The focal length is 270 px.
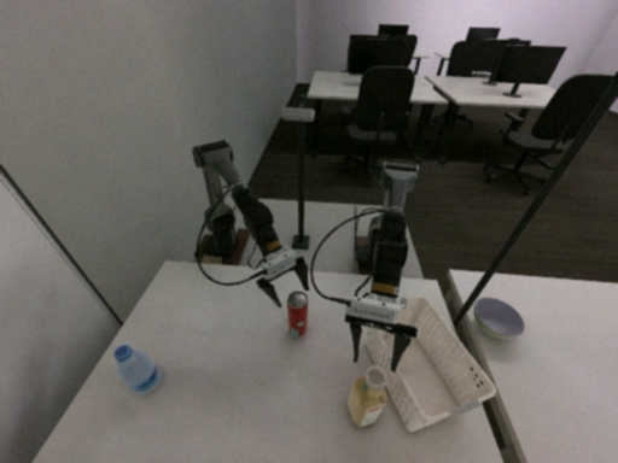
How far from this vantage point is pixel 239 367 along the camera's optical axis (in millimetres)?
728

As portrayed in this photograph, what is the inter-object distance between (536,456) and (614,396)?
0.307 m

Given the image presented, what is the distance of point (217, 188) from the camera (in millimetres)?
893

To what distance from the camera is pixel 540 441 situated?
24.20 inches

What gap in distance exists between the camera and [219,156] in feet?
2.439

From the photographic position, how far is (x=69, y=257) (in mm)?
785

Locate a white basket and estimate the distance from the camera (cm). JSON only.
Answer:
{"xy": [426, 385], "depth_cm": 70.2}

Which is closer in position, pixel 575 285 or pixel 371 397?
pixel 371 397

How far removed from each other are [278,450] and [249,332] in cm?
29.9

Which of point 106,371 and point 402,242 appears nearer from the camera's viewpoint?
point 402,242

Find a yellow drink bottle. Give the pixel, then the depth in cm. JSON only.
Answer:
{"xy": [367, 409], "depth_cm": 55.5}

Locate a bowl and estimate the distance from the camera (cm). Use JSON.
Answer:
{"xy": [507, 317], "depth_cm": 83.3}

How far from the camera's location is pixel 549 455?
59.7cm

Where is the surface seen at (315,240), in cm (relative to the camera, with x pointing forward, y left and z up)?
(118.6, -2.9, -4.0)

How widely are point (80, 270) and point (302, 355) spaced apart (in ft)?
2.352

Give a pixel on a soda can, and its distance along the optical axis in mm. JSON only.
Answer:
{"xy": [296, 328], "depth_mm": 761}

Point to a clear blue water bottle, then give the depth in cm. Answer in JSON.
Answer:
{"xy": [146, 380], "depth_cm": 64.3}

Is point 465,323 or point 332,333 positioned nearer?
point 332,333

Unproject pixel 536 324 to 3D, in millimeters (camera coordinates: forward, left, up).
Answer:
(844, -708, -291)

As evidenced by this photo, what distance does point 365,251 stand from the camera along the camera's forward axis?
1061mm

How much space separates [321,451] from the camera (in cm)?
59.5

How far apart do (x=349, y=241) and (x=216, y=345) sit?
66.5cm
